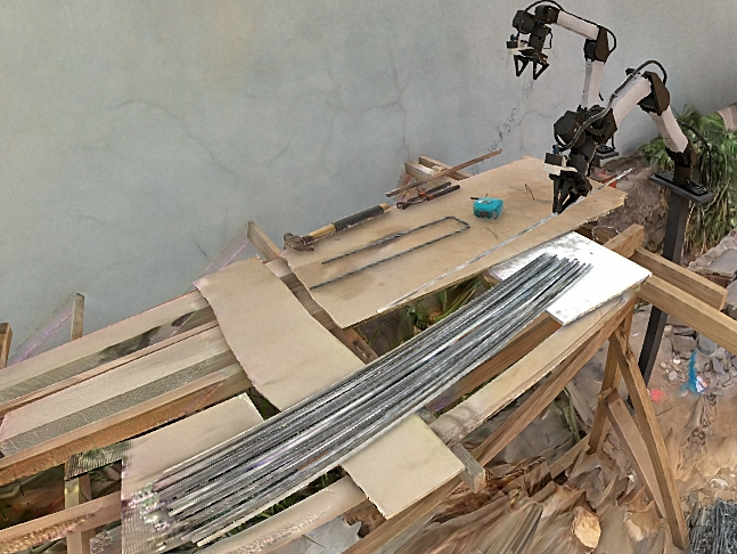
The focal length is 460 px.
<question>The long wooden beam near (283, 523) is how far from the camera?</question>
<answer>0.61 m.</answer>
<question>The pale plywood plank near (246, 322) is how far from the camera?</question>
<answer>1.05 m.</answer>
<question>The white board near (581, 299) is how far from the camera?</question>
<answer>0.90 m.</answer>
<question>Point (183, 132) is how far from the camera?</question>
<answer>1.55 m.</answer>
